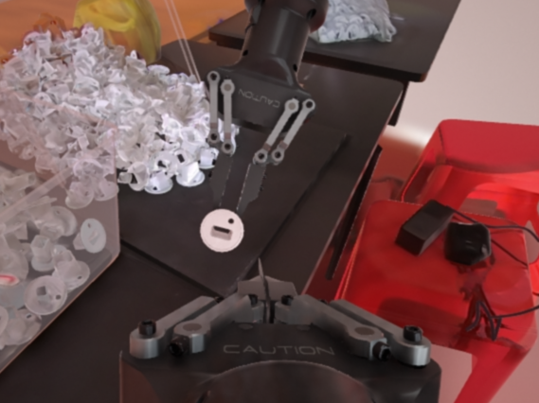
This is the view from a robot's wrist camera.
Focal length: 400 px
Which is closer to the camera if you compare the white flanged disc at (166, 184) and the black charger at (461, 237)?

The white flanged disc

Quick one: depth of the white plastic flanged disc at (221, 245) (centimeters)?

31.5 centimeters

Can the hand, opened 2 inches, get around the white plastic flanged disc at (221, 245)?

Yes

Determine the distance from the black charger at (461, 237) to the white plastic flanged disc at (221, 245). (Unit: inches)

24.4 inches

